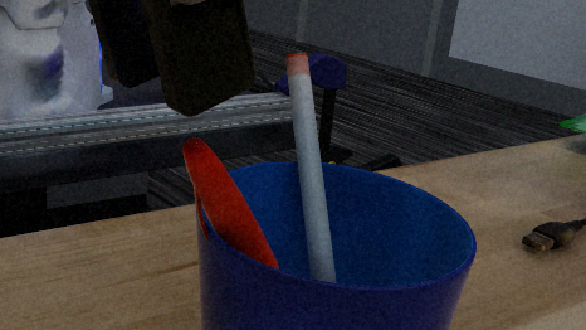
the white pen located at (303, 131) depth from viewpoint (m) = 0.241
Distance (the surface at (303, 306), the black usb cable located at (557, 236)) (m) = 0.289
the black usb cable located at (557, 236) camera distance (m) = 0.425
